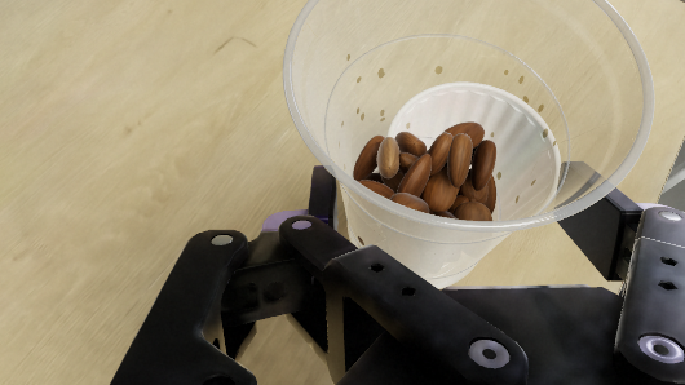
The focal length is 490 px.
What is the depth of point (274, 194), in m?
0.388
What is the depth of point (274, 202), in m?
0.385
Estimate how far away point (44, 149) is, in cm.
40.6
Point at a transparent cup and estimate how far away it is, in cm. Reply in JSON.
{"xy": [529, 76], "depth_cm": 17.6}
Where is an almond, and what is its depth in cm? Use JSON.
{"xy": [443, 180], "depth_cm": 19.7}
